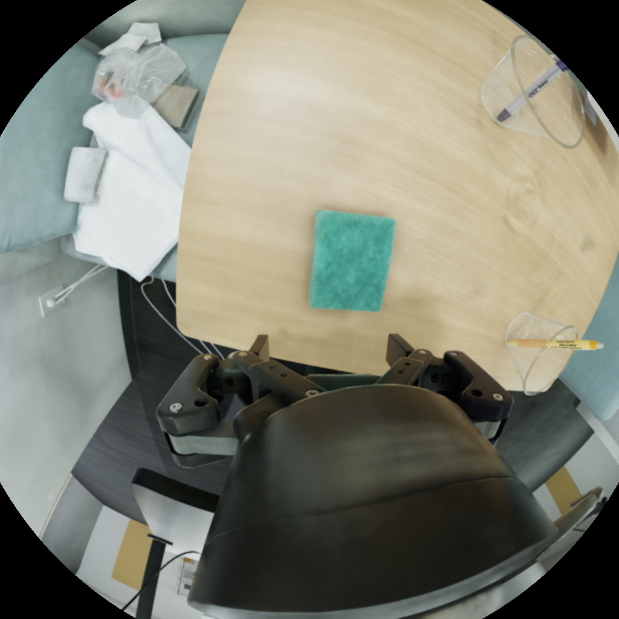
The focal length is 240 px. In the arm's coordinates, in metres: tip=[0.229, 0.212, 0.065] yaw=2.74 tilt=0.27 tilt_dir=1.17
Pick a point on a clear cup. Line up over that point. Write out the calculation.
Clear cup: pixel (528, 327)
Spot straight below the gripper: (324, 314)
Error right in the image ≈ 0.232 m
Error up in the image ≈ -0.001 m
Image right, in the arm's axes = (cos(yaw), sin(yaw)) = (cos(2.74), sin(2.74)) = (-0.920, 0.391)
Image up, in the arm's axes = (-sin(yaw), cos(yaw)) = (-0.391, -0.920)
Move = error right * image right + error up * image up = 0.232 * (-0.920, 0.391) + (-0.001) * (-0.391, -0.920) = (-0.213, 0.092) m
Target = tip + move = (0.229, 0.212) + (-0.213, 0.092) = (0.016, 0.304) m
Length of the move = sqrt((-0.213)^2 + 0.092^2) = 0.232 m
Already lined up (within 0.02 m)? 0.232 >= 0.02, so no
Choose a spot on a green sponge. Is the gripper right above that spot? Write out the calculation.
Green sponge: pixel (348, 238)
Spot straight below the gripper: (324, 314)
Error right in the image ≈ 0.015 m
Error up in the image ≈ 0.075 m
Image right, in the arm's axes = (cos(yaw), sin(yaw)) = (cos(2.74), sin(2.74)) = (-0.920, 0.391)
Image up, in the arm's axes = (-sin(yaw), cos(yaw)) = (-0.391, -0.920)
Move = error right * image right + error up * image up = 0.015 * (-0.920, 0.391) + 0.075 * (-0.391, -0.920) = (-0.043, -0.063) m
Target = tip + move = (0.229, 0.212) + (-0.043, -0.063) = (0.186, 0.149) m
Length of the move = sqrt((-0.043)^2 + (-0.063)^2) = 0.076 m
Lined up (within 0.02 m)? 0.076 >= 0.02, so no
